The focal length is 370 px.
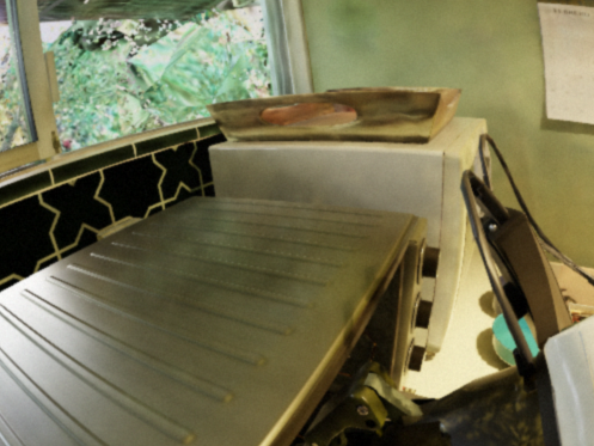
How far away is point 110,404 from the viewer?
0.15m

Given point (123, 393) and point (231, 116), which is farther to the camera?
point (231, 116)

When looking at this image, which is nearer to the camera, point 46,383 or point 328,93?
point 46,383

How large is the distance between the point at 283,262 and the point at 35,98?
1.519 ft

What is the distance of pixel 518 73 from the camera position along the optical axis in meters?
0.82

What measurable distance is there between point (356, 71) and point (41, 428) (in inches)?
43.18

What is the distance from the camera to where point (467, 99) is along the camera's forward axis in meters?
0.91

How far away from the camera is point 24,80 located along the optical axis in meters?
0.42

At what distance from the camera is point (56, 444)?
12.2cm

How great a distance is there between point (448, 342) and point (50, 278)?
21.88 inches

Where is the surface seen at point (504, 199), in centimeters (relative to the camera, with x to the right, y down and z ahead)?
(59.2, -7.5, 95.4)

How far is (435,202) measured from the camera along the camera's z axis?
1.427ft

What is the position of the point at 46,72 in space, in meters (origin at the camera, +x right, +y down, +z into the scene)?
(-0.372, -0.243, 0.450)

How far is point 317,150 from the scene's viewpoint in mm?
497

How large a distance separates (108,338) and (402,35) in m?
1.03

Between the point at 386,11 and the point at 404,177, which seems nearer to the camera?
the point at 404,177

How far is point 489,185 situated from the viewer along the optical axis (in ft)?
0.60
